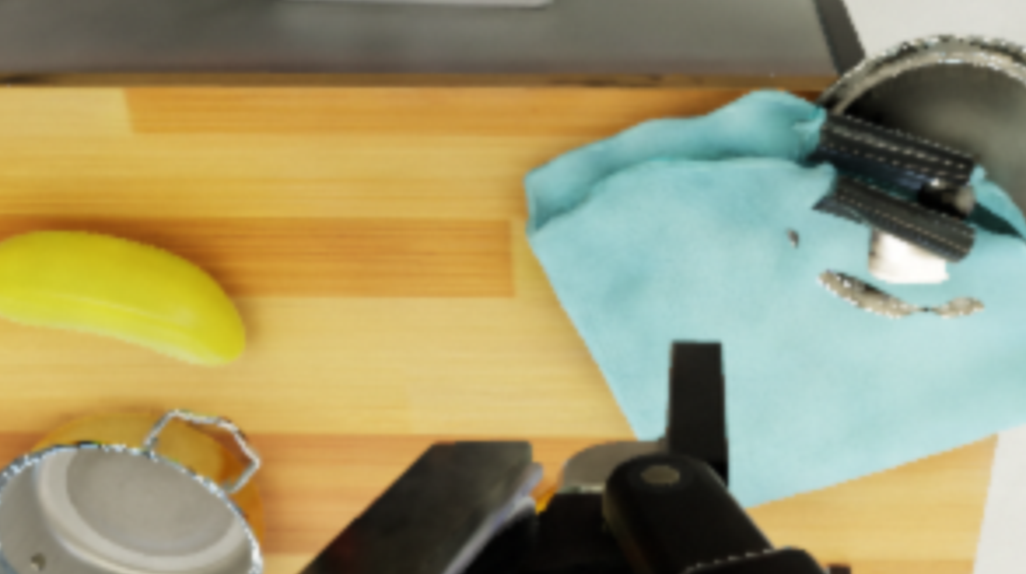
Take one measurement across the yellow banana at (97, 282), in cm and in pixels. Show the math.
Physical size ≈ 3.1 cm
Opposite edges: (87, 331), (108, 235)
Apparent size = √((108 - 87)² + (331 - 235)²) = 98 px
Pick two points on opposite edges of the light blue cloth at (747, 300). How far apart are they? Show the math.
Physical size ≈ 14.4 cm
Opposite edges: (592, 351), (1021, 213)
Apparent size = √((1021 - 592)² + (351 - 213)²) = 451 px
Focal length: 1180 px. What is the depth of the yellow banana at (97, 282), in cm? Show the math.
Distance from the camera = focal length · physical size / apparent size = 1180 · 3.1 / 98 = 37.3 cm
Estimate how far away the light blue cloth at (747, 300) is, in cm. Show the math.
Distance from the camera = focal length · physical size / apparent size = 1180 · 14.4 / 451 = 37.7 cm
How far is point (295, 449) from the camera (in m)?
0.43
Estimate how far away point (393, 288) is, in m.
0.40
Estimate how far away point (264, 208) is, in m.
0.38
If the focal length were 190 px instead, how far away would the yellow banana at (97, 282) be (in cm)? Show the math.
Distance from the camera = focal length · physical size / apparent size = 190 · 3.1 / 98 = 6.0 cm
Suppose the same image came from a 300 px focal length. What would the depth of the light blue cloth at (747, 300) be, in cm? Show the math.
Distance from the camera = focal length · physical size / apparent size = 300 · 14.4 / 451 = 9.6 cm
